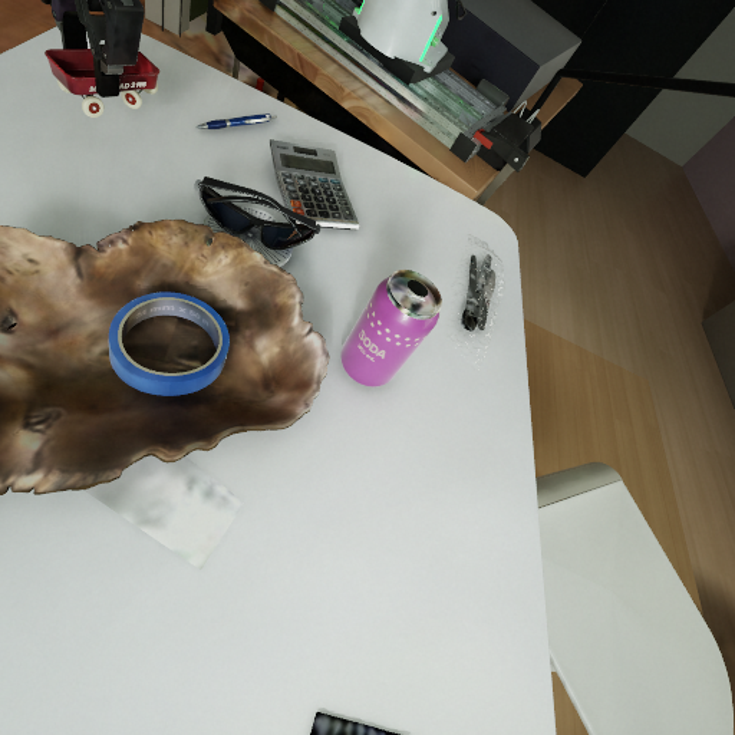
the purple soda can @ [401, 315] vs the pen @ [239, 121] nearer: purple soda can
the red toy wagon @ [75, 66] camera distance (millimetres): 459
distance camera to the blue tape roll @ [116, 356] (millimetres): 342
